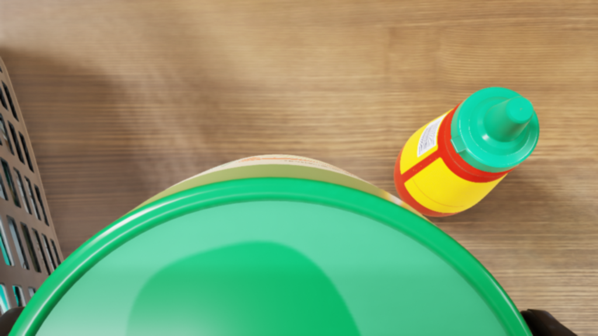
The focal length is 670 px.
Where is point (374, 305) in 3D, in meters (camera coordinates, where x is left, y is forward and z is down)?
(-0.008, 0.075, 0.015)

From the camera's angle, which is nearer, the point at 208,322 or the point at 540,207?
the point at 208,322

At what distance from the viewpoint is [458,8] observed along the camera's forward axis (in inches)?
20.06

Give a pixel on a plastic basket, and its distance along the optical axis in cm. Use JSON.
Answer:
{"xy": [29, 170], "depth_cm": 41.2}

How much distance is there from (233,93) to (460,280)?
16.81 inches

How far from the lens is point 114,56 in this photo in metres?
0.49

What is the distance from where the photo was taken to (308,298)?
0.244ft

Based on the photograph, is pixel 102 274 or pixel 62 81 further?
pixel 62 81

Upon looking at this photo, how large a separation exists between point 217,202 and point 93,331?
20 millimetres

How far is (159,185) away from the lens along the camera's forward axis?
476 mm

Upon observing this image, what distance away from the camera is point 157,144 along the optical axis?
482mm

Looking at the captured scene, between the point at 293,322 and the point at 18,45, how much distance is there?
1.571 feet

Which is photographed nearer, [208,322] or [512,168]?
[208,322]

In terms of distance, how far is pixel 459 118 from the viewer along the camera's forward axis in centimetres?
33.2

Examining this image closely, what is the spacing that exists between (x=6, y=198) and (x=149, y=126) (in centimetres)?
16.2

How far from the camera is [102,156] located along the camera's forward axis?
0.48 meters

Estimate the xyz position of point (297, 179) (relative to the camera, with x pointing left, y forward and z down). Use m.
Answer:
(0.000, 0.073, 0.001)

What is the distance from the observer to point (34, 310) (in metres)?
0.07
